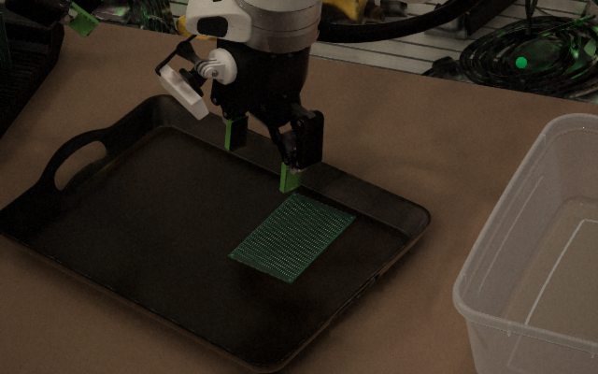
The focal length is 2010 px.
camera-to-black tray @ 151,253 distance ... 2.1 m.
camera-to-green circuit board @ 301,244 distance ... 2.1 m.
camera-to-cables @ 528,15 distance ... 2.5 m.
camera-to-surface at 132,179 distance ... 2.2 m.
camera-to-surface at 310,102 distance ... 2.3 m.
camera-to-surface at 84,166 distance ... 2.2 m.
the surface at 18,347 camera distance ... 2.0 m.
